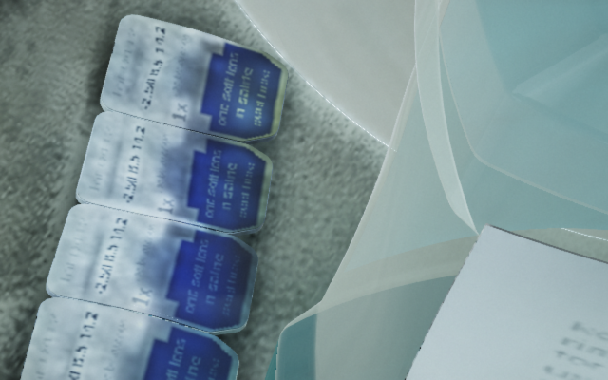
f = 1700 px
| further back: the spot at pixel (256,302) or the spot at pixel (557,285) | spot at pixel (256,302) |
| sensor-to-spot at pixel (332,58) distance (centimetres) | 58.0 |
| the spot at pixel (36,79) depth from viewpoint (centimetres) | 44.1 |
